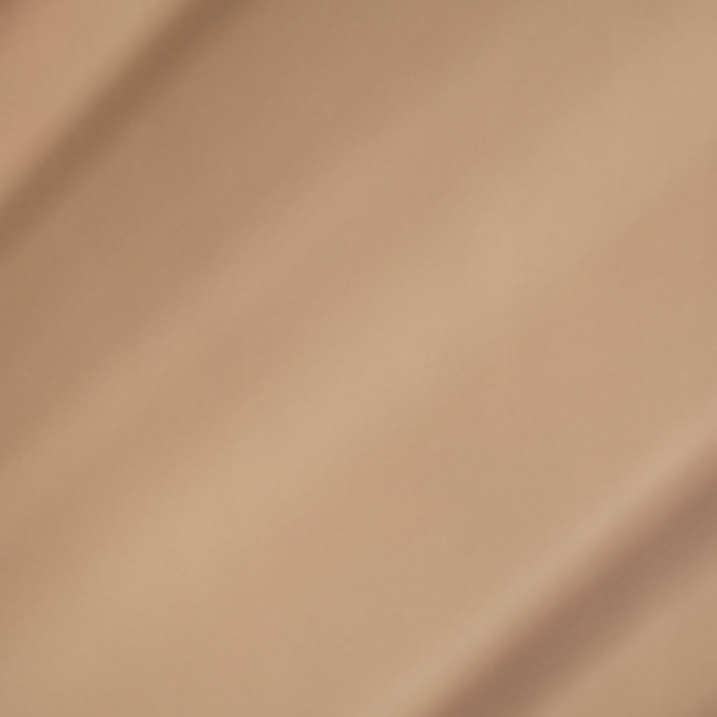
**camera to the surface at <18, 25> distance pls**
25.7 centimetres.

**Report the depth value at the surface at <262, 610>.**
27.2 centimetres.

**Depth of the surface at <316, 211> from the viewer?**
25.5 centimetres.

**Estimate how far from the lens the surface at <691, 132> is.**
24.3 centimetres.

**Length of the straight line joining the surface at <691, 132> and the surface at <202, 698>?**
11.1 centimetres.

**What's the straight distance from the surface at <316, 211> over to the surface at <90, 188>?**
3.2 centimetres.

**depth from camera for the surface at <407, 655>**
26.9 centimetres.

